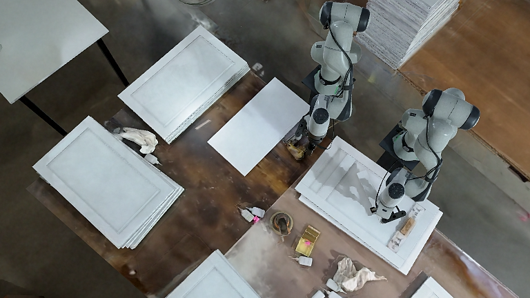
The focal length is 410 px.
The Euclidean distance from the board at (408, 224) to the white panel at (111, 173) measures 1.56 m.
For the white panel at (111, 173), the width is 0.39 m.
